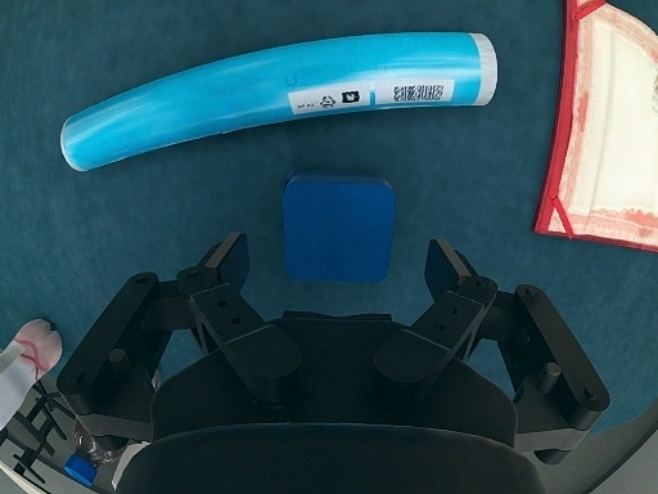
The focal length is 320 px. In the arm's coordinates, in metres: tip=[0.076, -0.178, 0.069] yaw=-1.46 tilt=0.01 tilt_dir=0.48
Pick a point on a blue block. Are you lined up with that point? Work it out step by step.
Blue block: pixel (321, 214)
Going straight down, the gripper lands at: (338, 228)
Gap right in the image ≈ -0.009 m
Gap up in the image ≈ 0.008 m
Image right, in the arm's axes = (cos(yaw), sin(yaw)) = (cos(-1.46), sin(-1.46)) = (0.111, -0.994)
Image up, in the arm's axes = (-sin(yaw), cos(yaw)) = (0.994, 0.111)
Move = gap right * image right + gap up * image up = -0.009 * (0.111, -0.994) + 0.008 * (0.994, 0.111) = (0.007, 0.010) m
Goal = tip + move = (0.076, -0.178) + (0.007, 0.010) = (0.083, -0.168) m
Length of the move = sqrt(0.007^2 + 0.010^2) = 0.012 m
Lined up (within 0.02 m)? 0.012 < 0.02, so yes
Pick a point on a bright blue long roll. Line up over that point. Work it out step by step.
Bright blue long roll: pixel (133, 126)
Going straight down, the gripper lands at: (338, 228)
Gap right in the image ≈ -0.132 m
Gap up in the image ≈ 0.061 m
Image right, in the arm's axes = (cos(yaw), sin(yaw)) = (cos(-1.46), sin(-1.46)) = (0.111, -0.994)
Image up, in the arm's axes = (-sin(yaw), cos(yaw)) = (0.994, 0.111)
Move = gap right * image right + gap up * image up = -0.132 * (0.111, -0.994) + 0.061 * (0.994, 0.111) = (0.046, 0.138) m
Goal = tip + move = (0.076, -0.178) + (0.046, 0.138) = (0.122, -0.040) m
Length of the move = sqrt(0.046^2 + 0.138^2) = 0.145 m
Lined up before the move (within 0.02 m)? 0.145 >= 0.02, so no
